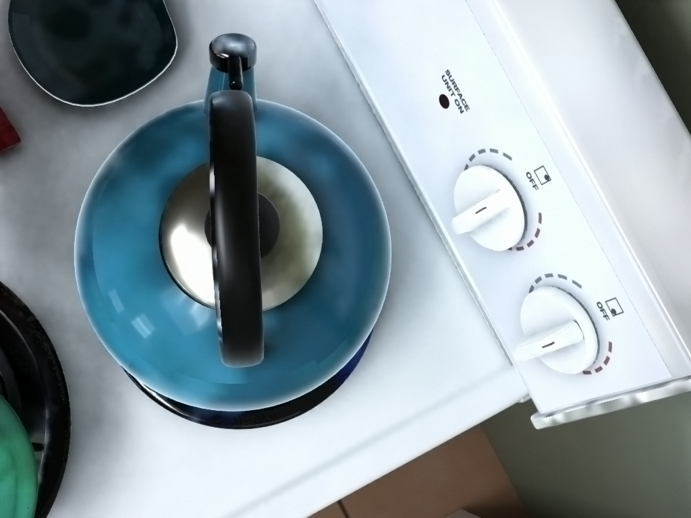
Tell me: the stove knob located at (568,339) or point (22,114), which is nearer the camera?
Answer:
The stove knob located at (568,339).
What's the camera depth reading for point (198,114)?
Answer:
620 mm.
What's the camera depth reading for point (167,414)?
Answer:
687 mm.
